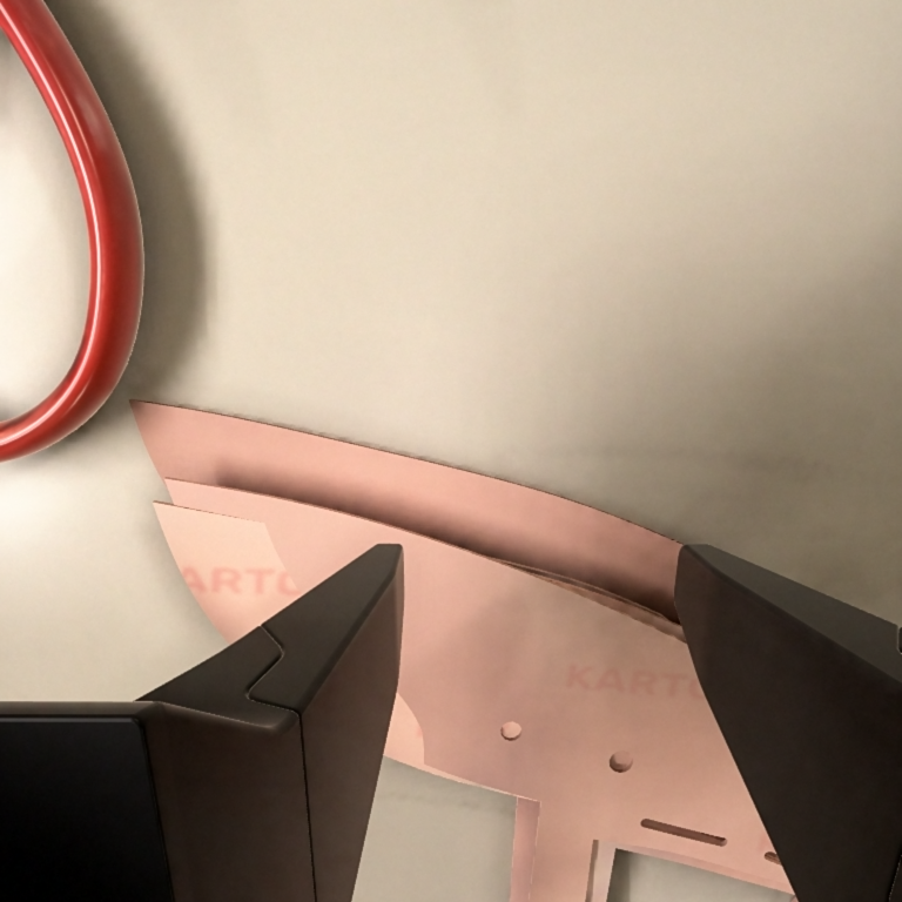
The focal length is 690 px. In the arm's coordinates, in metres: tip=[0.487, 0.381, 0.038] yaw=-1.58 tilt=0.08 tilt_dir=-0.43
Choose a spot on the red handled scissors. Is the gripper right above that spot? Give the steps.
Red handled scissors: pixel (36, 428)
Spot straight below the gripper: (512, 499)
Gap right in the image ~ -0.089 m
Gap up in the image ~ 0.018 m
Image right, in the arm's axes = (cos(yaw), sin(yaw)) = (cos(-1.58), sin(-1.58)) = (-0.009, -1.000)
Image up, in the arm's axes = (-sin(yaw), cos(yaw)) = (1.000, -0.009)
Move = gap right * image right + gap up * image up = -0.089 * (-0.009, -1.000) + 0.018 * (1.000, -0.009) = (0.019, 0.089) m
New position = tip + move = (0.487, 0.381) + (0.019, 0.089) = (0.506, 0.470) m
Length of the move = sqrt(0.019**2 + 0.089**2) = 0.091 m
Lined up (within 0.02 m)? 0.091 >= 0.02, so no
